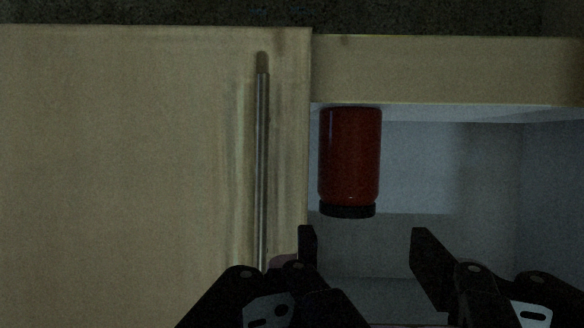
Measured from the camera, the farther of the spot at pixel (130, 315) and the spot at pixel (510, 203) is the spot at pixel (510, 203).
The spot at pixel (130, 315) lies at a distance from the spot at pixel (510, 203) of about 630 mm.
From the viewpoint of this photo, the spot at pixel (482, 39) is 325 mm away.
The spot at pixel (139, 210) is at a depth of 332 mm.
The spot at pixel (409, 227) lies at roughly 618 mm from the camera.
